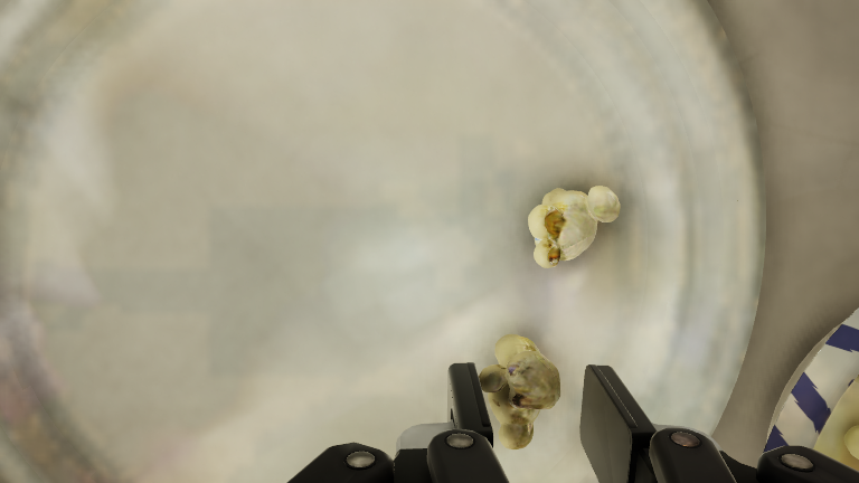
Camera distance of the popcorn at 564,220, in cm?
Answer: 17.0
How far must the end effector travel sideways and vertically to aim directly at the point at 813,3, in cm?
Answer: 8.1 right; 9.9 up
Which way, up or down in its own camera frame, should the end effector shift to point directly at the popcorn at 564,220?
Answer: up
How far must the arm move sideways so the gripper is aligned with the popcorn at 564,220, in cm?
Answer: 1.0 right
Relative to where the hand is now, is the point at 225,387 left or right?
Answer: left
